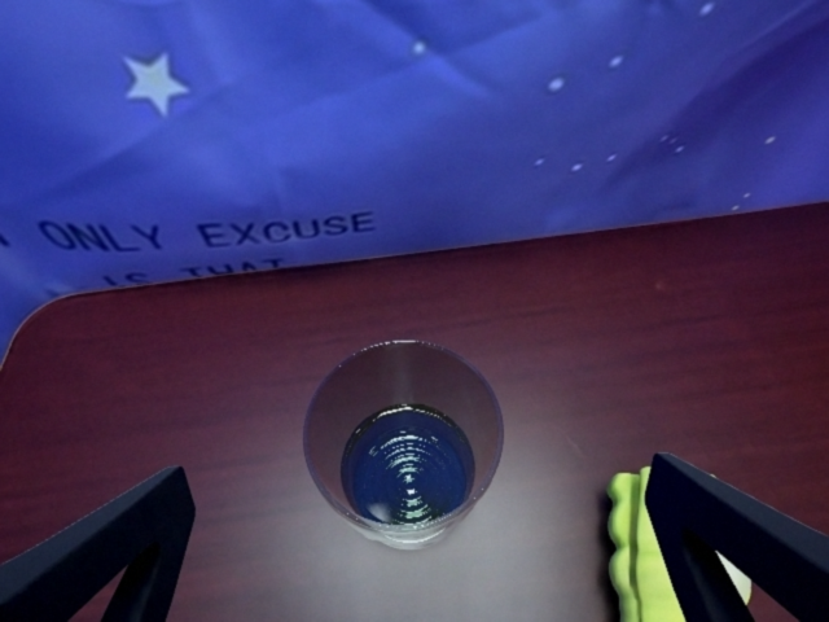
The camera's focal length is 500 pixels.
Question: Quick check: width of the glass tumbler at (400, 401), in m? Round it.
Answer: 0.08 metres

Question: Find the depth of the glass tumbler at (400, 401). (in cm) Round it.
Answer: 26 centimetres

